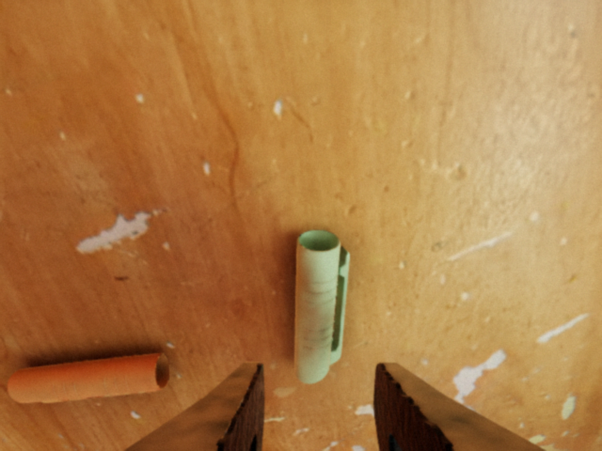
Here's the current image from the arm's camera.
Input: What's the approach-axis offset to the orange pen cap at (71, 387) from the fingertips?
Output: 0.028 m
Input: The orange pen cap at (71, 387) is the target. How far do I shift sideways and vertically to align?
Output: 0.088 m left / 0.024 m down
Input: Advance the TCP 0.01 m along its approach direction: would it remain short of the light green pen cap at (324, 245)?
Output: Yep
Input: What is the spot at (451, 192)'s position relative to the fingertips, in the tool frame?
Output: 0.039 m right / 0.049 m up / 0.023 m forward
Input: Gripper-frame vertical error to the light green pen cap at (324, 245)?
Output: 0.031 m up
